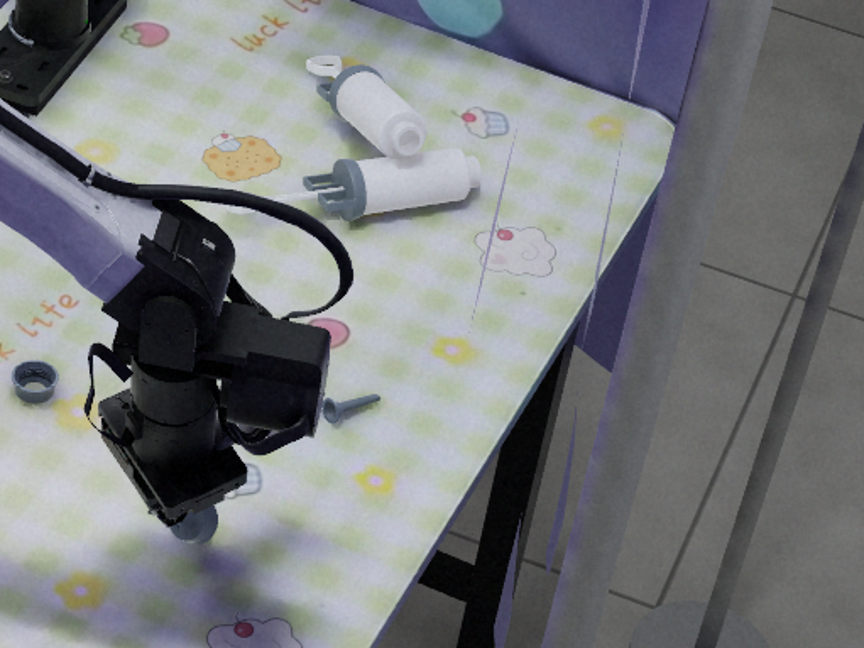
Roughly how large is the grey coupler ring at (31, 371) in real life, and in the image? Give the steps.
True size ≈ 3.3 cm
Opposite edges: (13, 382), (57, 382)
Size in the image = 57 - 13 = 44 px
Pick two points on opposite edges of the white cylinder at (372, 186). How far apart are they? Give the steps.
True size ≈ 4.4 cm
Opposite edges: (370, 159), (375, 212)
Size in the image = √((375 - 370)² + (212 - 159)²) = 53 px
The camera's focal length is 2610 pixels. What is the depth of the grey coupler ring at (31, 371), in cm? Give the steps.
Distance from the camera = focal length · true size / size in the image = 2610 · 3.3 / 44 = 195.8 cm
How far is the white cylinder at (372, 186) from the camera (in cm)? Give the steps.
Distance from the camera = focal length · true size / size in the image = 2610 · 4.4 / 53 = 216.7 cm
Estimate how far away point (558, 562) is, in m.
2.966
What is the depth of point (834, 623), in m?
2.948
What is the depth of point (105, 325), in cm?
206.3
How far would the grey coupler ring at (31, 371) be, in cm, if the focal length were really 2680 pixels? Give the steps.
Distance from the camera = focal length · true size / size in the image = 2680 · 3.3 / 44 = 201.0 cm
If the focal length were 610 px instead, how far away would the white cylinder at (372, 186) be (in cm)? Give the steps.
Distance from the camera = focal length · true size / size in the image = 610 · 4.4 / 53 = 50.6 cm
